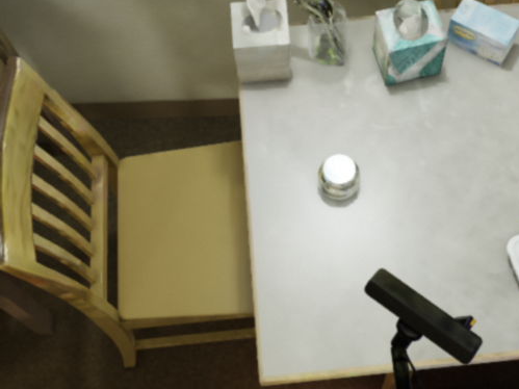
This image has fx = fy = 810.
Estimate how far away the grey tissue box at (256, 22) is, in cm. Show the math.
Actual span: about 10.9 cm
Opposite edges: (231, 25), (287, 20)
Span in the image = sqrt((287 - 231)^2 + (25 - 20)^2) = 56 px
Distance = focal length * actual span / span in the image = 810 * 10.9 / 56 = 157.7 cm
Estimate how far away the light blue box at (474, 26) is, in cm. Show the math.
Actual span: about 14.4 cm
Opposite edges: (451, 16), (512, 45)
Span in the image = sqrt((512 - 451)^2 + (45 - 16)^2) = 68 px
Distance = focal length * actual span / span in the image = 810 * 14.4 / 68 = 171.5 cm
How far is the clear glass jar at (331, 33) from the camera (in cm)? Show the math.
Actual span: about 8.0 cm
Opposite edges: (307, 33), (348, 33)
Span in the image = 348 - 307 = 41 px
Distance = focal length * actual span / span in the image = 810 * 8.0 / 41 = 158.0 cm
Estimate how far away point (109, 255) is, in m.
2.31
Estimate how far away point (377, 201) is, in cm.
156.4
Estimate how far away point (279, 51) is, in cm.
157.8
